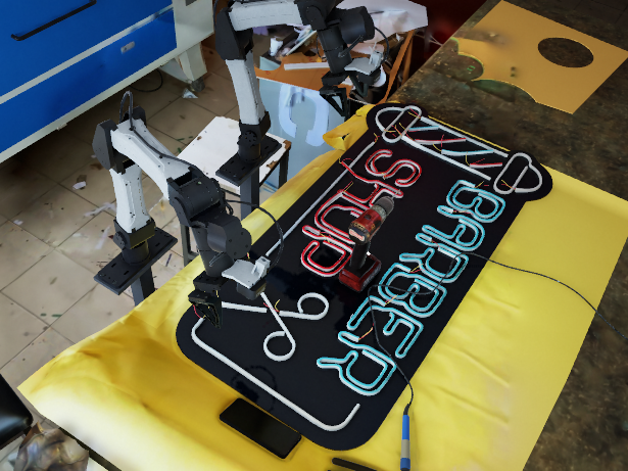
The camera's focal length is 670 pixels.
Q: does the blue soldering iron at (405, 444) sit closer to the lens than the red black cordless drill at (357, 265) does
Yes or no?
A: Yes.
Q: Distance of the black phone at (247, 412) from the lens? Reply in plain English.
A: I'd say 1.38 m.
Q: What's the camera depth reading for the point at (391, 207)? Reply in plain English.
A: Around 1.54 m.
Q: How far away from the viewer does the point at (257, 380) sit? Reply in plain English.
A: Somewhere near 1.44 m.
